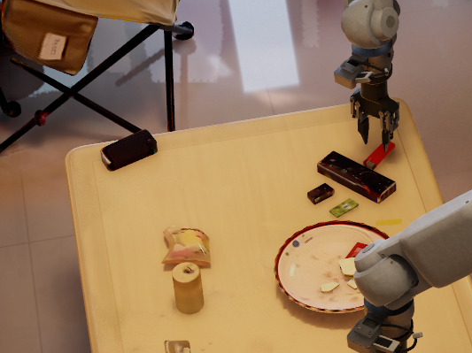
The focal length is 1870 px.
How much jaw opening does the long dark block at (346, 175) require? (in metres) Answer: 0.05
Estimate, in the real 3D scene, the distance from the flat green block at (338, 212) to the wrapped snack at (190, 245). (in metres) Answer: 0.29
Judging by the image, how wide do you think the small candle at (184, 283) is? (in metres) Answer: 0.05
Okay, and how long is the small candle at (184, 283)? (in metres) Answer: 0.09
